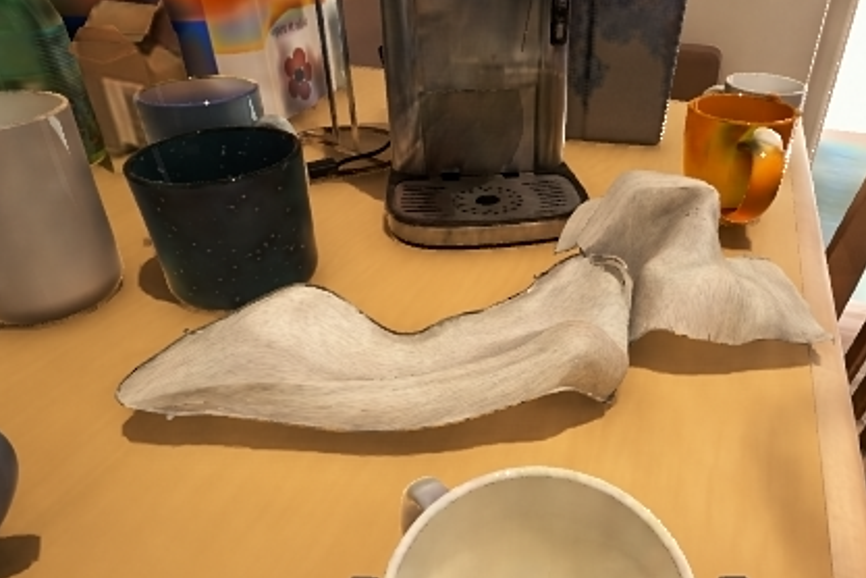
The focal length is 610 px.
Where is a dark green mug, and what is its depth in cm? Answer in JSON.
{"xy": [250, 240], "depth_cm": 38.0}
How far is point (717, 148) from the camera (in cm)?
47.9
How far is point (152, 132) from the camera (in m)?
0.433
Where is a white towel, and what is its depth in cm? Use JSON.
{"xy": [312, 342], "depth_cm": 32.1}
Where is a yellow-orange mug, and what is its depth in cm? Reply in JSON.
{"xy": [725, 136], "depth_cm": 47.2}
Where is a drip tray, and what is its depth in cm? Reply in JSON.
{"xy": [445, 202], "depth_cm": 50.2}
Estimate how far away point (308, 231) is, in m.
0.421
